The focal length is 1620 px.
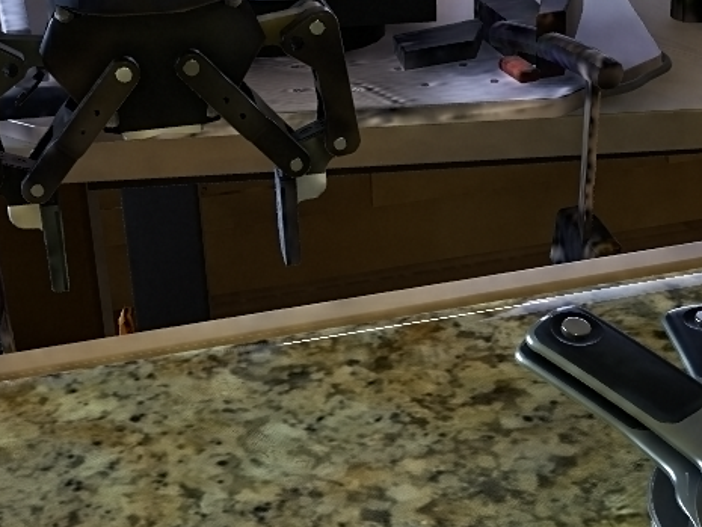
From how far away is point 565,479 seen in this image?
0.516 metres

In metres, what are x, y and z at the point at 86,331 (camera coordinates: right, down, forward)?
(-0.167, 0.043, 1.031)

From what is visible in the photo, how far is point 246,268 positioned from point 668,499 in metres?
2.122

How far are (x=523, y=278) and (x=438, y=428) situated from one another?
7.64 inches

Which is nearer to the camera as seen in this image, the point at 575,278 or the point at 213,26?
the point at 213,26

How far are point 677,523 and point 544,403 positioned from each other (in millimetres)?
106

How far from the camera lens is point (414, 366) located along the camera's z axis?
58.2 cm

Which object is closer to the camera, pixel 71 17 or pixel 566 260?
pixel 71 17

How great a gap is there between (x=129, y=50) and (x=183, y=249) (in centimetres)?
154.1

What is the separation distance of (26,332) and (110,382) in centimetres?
46.3

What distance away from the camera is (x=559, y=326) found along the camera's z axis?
1.525 ft

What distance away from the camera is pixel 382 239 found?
8.506ft

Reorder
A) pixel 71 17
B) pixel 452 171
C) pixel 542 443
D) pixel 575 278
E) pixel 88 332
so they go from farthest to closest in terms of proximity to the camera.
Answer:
pixel 452 171 → pixel 88 332 → pixel 575 278 → pixel 71 17 → pixel 542 443

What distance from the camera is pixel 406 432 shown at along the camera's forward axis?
21.43 inches

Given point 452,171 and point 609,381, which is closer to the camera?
point 609,381

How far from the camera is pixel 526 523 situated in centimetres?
49.7

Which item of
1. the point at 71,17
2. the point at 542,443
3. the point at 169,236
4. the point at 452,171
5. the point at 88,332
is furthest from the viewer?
the point at 452,171

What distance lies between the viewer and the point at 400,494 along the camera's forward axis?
20.19 inches

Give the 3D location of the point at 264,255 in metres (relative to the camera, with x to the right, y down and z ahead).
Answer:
(-0.135, -0.012, 2.553)

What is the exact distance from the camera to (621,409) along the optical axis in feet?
1.470

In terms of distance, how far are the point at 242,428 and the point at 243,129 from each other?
5.14 inches

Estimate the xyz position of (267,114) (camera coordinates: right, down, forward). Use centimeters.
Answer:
(-3.2, -5.8, 63.4)

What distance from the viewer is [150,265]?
215.6cm
